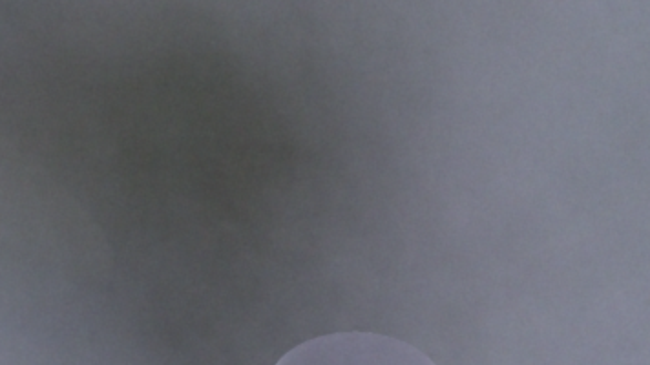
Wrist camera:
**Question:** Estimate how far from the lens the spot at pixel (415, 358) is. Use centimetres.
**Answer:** 12.0 centimetres

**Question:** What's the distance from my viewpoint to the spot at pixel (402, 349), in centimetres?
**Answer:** 11.9 centimetres

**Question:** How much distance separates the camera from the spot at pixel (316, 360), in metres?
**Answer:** 0.118 metres

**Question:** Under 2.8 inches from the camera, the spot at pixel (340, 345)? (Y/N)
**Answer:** N

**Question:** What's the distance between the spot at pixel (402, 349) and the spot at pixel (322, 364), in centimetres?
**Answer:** 1.2 centimetres

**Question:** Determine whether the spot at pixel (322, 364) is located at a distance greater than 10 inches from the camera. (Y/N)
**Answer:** N

